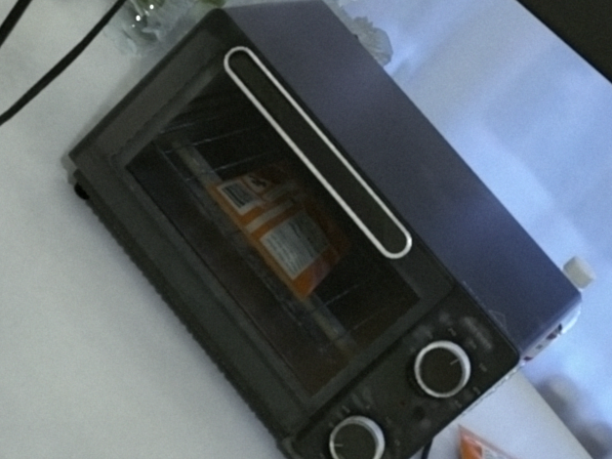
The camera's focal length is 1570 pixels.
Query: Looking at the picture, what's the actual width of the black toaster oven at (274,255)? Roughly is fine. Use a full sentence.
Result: The black toaster oven at (274,255) is approximately 1 foot in width.
